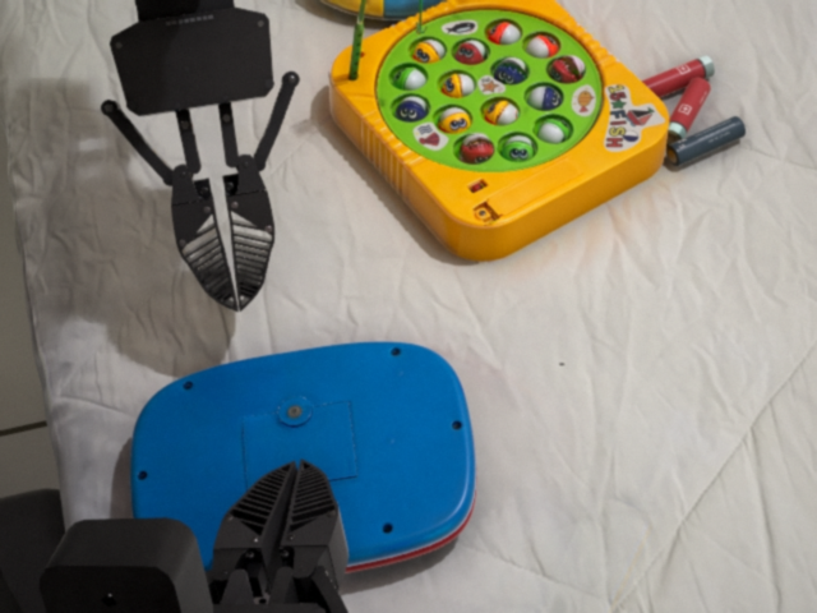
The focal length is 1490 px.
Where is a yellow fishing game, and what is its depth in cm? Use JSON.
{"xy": [605, 166], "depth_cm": 86.6}
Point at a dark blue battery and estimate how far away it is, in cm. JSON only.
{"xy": [702, 139], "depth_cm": 89.8}
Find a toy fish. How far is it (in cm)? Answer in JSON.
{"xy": [540, 100], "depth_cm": 89.9}
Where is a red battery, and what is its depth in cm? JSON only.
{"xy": [696, 69], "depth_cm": 93.4}
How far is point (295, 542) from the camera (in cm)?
65.7
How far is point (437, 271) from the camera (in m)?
0.863
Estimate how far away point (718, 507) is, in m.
0.767
